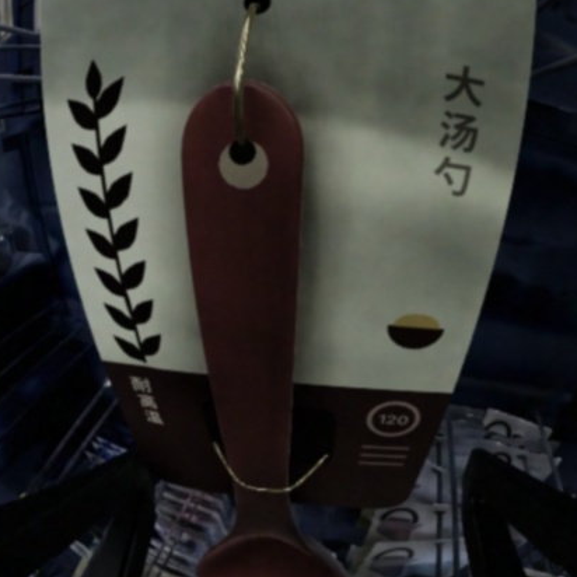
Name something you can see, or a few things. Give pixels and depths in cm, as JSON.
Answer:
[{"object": "metal display hooks", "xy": [2, 79], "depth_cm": 16.6}]

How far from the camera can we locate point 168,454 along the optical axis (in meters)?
0.084

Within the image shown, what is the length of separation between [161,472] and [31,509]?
0.141 ft

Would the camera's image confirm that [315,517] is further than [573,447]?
Yes

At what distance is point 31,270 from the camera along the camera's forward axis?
0.508 m

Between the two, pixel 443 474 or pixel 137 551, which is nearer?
pixel 137 551

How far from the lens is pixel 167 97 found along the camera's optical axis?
0.045 m

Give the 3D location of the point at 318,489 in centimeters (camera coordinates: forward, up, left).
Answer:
(8.2, -4.9, -0.7)

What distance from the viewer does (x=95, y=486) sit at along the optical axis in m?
0.065

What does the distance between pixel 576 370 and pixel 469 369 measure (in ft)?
0.463

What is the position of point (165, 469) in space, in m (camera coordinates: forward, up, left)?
(0.088, -0.047, 0.034)

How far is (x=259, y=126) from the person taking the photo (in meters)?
0.040

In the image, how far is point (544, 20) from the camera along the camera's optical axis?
0.699 feet

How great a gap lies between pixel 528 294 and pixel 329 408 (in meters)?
0.361

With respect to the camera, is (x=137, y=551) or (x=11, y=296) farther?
(x=11, y=296)

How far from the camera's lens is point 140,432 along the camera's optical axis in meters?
0.081

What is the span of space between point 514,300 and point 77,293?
0.620m

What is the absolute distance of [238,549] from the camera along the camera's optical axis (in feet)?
0.470
